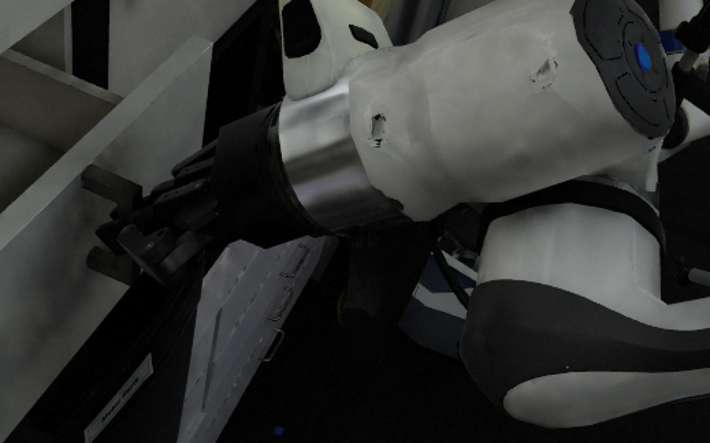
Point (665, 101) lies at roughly 15 inches from the camera.
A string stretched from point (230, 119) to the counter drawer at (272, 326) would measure 38 inches.
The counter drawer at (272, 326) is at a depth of 82 inches.
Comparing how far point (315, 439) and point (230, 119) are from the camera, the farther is point (315, 439).
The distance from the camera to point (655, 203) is 18 inches.
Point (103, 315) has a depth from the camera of 27 inches.
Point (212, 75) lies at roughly 46 inches from the camera.
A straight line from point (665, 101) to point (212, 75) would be 33 inches long.
